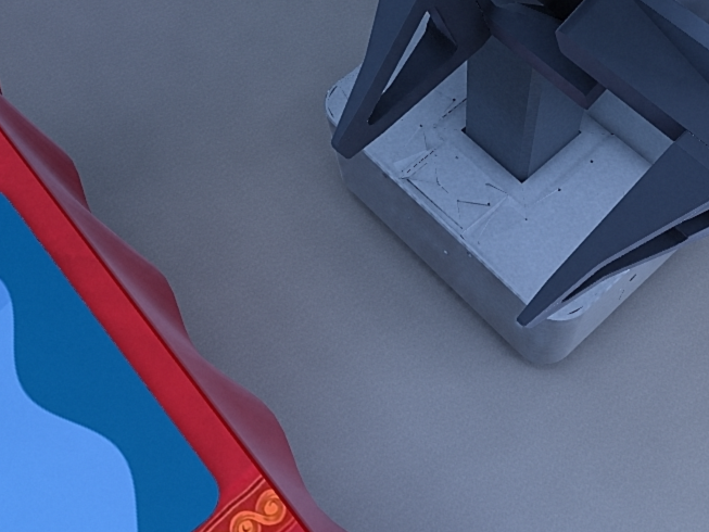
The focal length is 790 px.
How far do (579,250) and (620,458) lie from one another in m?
0.992

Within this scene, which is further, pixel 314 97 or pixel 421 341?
pixel 314 97

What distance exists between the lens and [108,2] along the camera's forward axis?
1.609m

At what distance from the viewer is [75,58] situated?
155.8 centimetres

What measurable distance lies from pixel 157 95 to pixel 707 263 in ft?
3.355

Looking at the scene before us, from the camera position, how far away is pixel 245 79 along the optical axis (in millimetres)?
1494

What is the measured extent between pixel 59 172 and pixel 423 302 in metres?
0.673

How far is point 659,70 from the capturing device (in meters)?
0.223

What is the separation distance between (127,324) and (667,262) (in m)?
0.996

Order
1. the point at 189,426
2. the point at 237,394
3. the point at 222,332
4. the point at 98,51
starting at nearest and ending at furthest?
1. the point at 189,426
2. the point at 237,394
3. the point at 222,332
4. the point at 98,51

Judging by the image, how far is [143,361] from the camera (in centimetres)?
48.0

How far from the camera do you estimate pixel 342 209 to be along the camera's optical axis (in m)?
1.357

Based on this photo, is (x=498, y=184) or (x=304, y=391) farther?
(x=304, y=391)

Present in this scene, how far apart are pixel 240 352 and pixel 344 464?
9.74 inches

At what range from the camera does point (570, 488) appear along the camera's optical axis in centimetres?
112.0

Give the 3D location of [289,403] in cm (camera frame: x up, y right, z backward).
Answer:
(-21.2, -9.9, -122.5)

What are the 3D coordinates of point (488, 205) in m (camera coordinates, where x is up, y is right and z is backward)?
(0.082, 0.183, -1.062)

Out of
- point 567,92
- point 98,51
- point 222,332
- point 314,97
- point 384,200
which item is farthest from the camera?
point 98,51

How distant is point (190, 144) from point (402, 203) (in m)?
0.493

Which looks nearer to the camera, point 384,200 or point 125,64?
point 384,200

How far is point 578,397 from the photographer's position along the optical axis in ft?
3.848

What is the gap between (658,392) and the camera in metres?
1.161

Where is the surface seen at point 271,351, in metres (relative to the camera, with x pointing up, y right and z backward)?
(-0.135, -0.129, -1.264)
